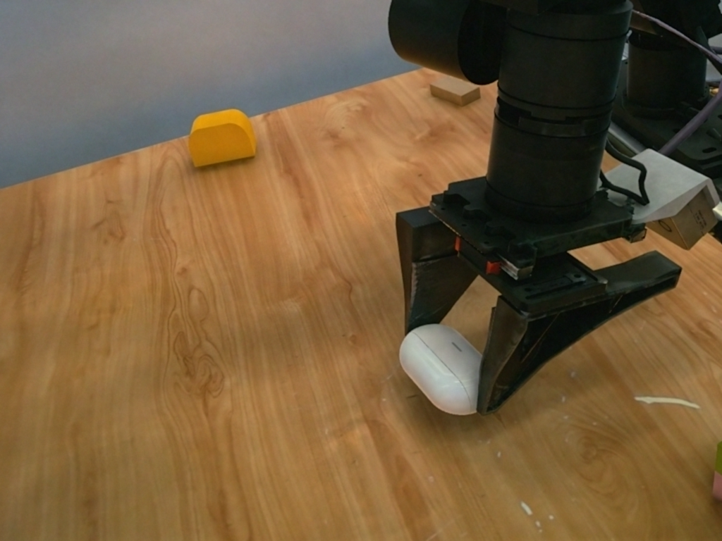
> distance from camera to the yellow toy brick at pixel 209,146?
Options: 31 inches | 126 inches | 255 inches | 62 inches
31 inches
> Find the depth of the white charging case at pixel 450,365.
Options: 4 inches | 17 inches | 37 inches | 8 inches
17 inches
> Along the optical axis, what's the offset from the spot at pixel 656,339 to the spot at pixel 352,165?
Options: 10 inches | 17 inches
10 inches
